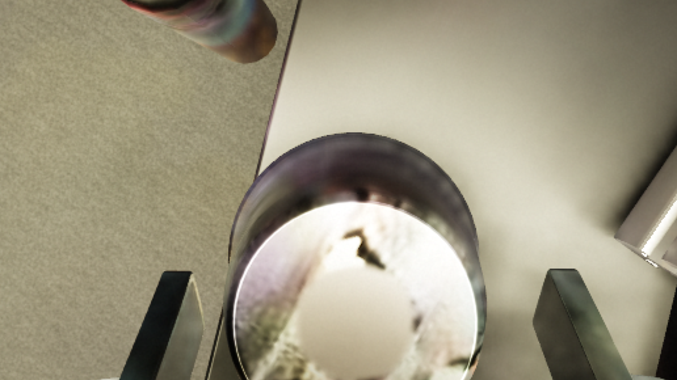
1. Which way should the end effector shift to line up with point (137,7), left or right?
Left
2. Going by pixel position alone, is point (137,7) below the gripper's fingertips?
No
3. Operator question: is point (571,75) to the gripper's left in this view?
No
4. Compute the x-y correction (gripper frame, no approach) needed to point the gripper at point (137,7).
Left by 5.6 centimetres, then up by 6.5 centimetres
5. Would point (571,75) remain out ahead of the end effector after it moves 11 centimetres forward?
No
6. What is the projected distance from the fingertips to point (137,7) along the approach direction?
About 1.8 centimetres
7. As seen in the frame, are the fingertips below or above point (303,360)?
Above
